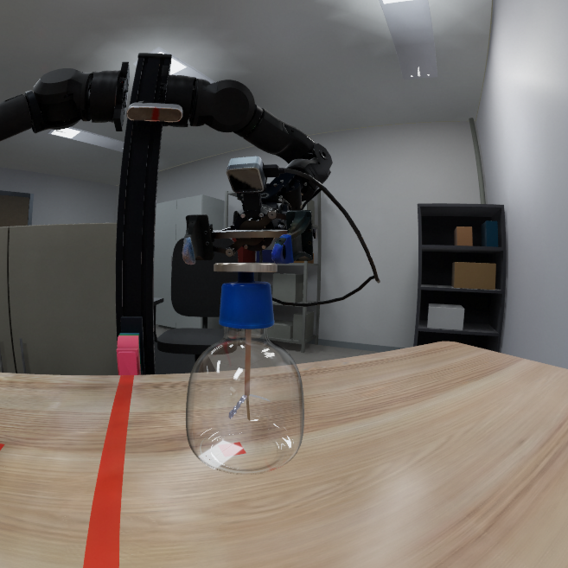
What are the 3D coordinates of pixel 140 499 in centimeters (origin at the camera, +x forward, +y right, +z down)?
(15.6, -9.1, 14.5)

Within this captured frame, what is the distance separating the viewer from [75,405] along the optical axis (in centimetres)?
27.0

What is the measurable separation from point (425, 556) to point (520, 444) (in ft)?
0.57

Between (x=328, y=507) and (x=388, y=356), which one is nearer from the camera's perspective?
(x=328, y=507)

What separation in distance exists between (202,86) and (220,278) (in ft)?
5.49

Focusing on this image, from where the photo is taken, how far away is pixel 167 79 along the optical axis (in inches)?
16.84

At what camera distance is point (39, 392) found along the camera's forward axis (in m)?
0.28

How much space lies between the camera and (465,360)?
491 mm

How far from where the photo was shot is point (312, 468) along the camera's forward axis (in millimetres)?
215

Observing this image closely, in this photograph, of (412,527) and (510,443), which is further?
(510,443)

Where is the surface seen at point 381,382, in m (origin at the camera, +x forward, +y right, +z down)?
(0.406, 0.139, 0.136)

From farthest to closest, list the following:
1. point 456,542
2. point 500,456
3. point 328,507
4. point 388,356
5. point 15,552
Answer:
point 388,356, point 500,456, point 328,507, point 456,542, point 15,552

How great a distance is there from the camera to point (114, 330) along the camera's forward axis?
2.950ft

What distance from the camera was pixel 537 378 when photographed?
363mm

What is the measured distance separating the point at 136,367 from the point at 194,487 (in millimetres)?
258

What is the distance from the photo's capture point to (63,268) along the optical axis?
2.701 ft

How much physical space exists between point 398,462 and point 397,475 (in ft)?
0.06
